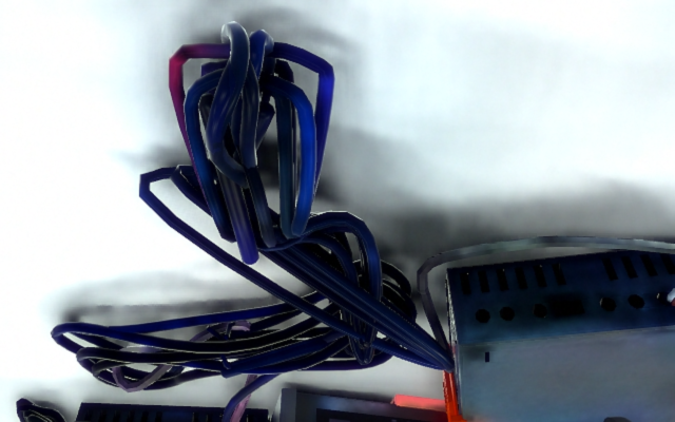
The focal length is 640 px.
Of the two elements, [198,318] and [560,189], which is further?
[198,318]

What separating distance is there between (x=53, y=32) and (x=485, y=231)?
0.387ft

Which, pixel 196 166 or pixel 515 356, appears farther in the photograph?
pixel 515 356

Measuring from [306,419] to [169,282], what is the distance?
0.073m

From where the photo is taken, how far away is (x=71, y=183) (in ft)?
0.537

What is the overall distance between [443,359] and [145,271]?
91 mm

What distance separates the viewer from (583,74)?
141 millimetres

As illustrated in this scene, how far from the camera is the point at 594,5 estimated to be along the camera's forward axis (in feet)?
0.424

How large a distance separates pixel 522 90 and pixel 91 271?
132 mm

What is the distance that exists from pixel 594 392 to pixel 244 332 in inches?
4.12

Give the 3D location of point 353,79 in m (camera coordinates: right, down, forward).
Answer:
(0.004, -0.029, 0.142)

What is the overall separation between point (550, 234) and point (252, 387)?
4.19 inches

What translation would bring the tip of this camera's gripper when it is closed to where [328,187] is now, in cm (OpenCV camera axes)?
(-0.4, -4.5, 6.0)

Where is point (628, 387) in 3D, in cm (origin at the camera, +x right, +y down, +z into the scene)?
(8.3, 5.0, 18.1)

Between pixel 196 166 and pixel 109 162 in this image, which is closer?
pixel 196 166

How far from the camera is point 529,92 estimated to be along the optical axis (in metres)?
0.144

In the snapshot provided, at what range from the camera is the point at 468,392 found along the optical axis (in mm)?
183

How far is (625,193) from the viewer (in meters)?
0.167

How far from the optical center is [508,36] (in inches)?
5.28

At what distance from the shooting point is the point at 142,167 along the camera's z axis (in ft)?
0.525

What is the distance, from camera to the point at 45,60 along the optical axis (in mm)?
138

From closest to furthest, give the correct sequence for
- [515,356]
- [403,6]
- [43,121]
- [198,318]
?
[403,6], [43,121], [515,356], [198,318]

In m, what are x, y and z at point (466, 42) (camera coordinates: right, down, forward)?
(0.027, -0.036, 0.135)

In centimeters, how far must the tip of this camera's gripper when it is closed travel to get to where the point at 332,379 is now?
13.0

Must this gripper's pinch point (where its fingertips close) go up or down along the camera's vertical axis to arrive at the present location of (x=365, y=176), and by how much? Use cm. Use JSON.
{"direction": "up", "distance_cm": 4.8}

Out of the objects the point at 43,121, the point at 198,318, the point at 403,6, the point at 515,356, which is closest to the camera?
the point at 403,6

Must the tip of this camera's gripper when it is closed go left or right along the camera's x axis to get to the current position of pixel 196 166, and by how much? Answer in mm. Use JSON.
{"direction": "left", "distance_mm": 32}
